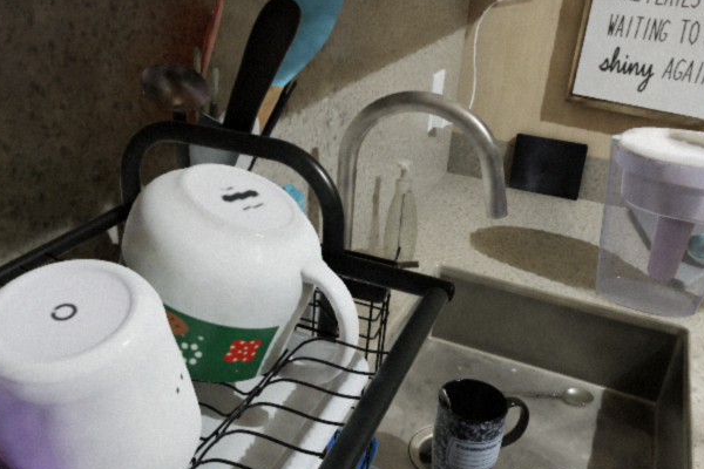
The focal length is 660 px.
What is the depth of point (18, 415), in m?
0.26
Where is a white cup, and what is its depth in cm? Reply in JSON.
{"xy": [51, 393], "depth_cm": 25.3}
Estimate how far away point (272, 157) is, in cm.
42.8
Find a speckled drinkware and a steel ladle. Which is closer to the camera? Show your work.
Speckled drinkware: pixel (472, 412), depth ≈ 88.9 cm
Steel ladle: pixel (180, 87), depth ≈ 45.9 cm
Comparison: 45.9 < 88.9
Answer: steel ladle
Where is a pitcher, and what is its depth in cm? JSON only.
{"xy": [658, 247], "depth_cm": 97.8}
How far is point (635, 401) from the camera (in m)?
1.07
